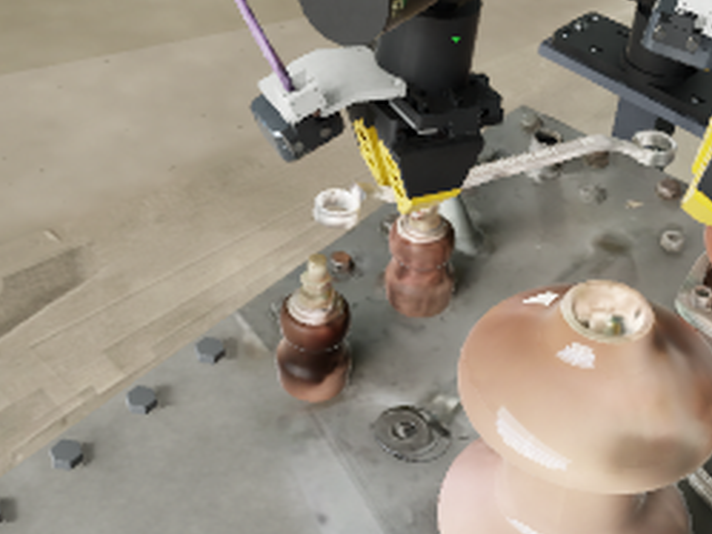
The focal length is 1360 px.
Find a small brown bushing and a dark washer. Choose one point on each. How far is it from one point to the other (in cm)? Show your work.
Small brown bushing: at (313, 344), depth ≈ 86.9 cm
Dark washer: at (384, 424), depth ≈ 88.3 cm
Difference across the image ≈ 7.0 cm
Depth difference = 88.3 - 86.9 = 1.4 cm
Total distance = sqrt(difference across the image^2 + depth difference^2) = sqrt(7.0^2 + 1.4^2) = 7.1 cm
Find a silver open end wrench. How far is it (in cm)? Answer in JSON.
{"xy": [701, 484], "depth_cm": 86.1}
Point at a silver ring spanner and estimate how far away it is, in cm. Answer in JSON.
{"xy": [530, 161], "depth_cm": 88.0}
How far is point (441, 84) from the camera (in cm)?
77.4
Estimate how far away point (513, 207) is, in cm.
108.0
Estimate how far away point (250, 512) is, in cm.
82.5
